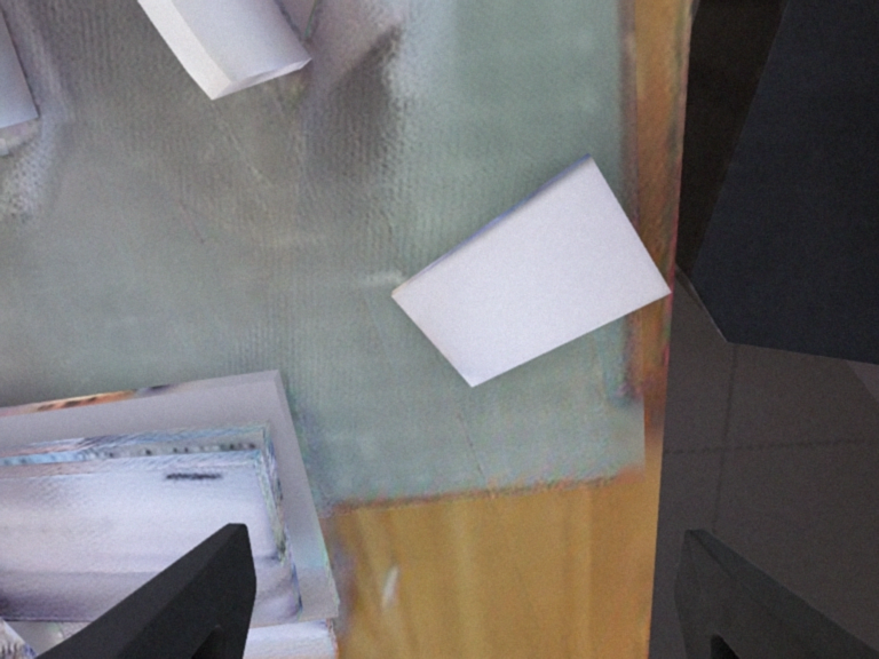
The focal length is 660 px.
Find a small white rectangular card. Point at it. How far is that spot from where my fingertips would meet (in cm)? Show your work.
Where the fingertips would meet: at (463, 556), depth ≈ 10.5 cm
Small white rectangular card: at (500, 319), depth ≈ 14.1 cm
Ahead = object depth − fingertip depth = 14.1 − 10.5 = 3.6 cm
Right of the fingertips ≈ 0.9 cm
Down from the fingertips ≈ -3.8 cm
Total distance = √(ahead² + right² + down²) = √(3.6² + 0.9² + (-3.8)²) = 5.3 cm
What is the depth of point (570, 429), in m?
0.158
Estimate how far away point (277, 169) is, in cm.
13.1
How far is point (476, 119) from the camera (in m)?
0.126
